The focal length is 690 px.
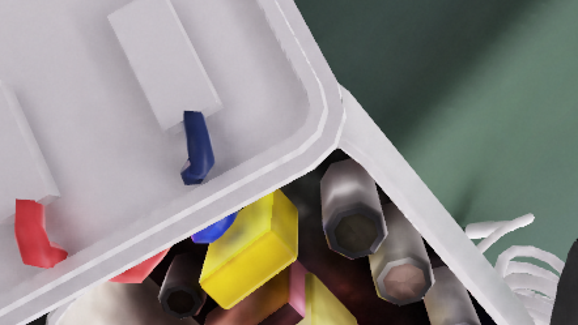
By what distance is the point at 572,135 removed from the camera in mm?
310

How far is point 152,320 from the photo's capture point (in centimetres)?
7.7

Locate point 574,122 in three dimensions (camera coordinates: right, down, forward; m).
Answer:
(0.128, -0.018, 0.306)

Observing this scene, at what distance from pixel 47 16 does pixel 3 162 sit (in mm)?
11

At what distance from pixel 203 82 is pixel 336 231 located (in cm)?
2.4

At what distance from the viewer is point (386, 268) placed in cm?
6.5

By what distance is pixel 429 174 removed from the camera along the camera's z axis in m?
0.311

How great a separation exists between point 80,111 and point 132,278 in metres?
0.017

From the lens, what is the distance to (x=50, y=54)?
50 millimetres

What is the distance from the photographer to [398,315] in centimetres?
8.1

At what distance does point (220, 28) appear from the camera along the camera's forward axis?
48 millimetres

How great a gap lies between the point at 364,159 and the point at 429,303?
2.8cm

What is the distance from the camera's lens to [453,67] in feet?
0.919

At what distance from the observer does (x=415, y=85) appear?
11.13 inches

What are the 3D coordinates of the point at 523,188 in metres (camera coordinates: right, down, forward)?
(0.112, 0.012, 0.325)

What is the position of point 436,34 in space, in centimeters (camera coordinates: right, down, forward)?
(5.8, -5.0, 27.1)

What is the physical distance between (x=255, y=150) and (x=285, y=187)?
30 mm

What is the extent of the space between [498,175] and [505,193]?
0.042 ft
